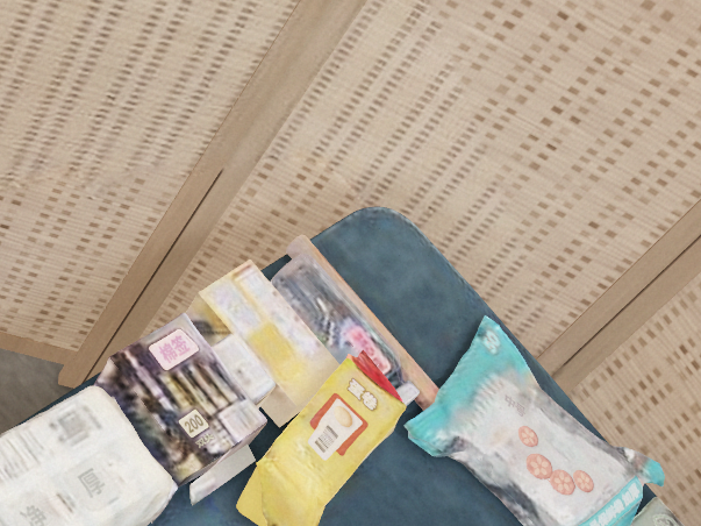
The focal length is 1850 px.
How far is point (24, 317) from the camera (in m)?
2.475
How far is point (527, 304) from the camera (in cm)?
224.0
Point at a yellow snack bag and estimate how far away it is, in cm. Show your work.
Location: (313, 441)
Edges: (287, 426), (352, 473)
Span in the image = sqrt((352 - 287)^2 + (473 - 426)^2) = 80 px
Physical span: about 6.9 cm
Distance from the camera = focal length * physical span / span in the image = 1850 * 6.9 / 80 = 159.6 cm
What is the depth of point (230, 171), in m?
2.191
